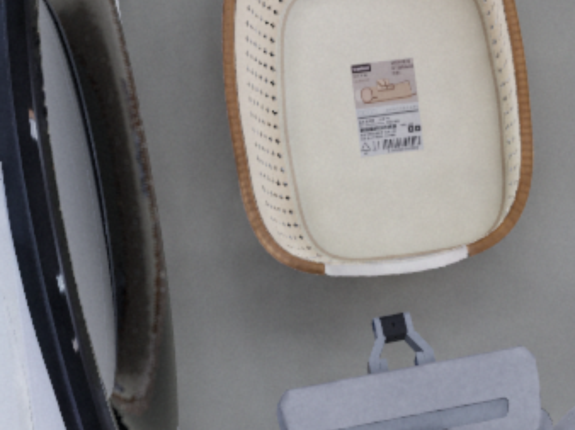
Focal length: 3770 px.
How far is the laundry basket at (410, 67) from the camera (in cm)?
301.1
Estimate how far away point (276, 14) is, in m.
3.156
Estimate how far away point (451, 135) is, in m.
3.145
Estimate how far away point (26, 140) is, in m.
2.448
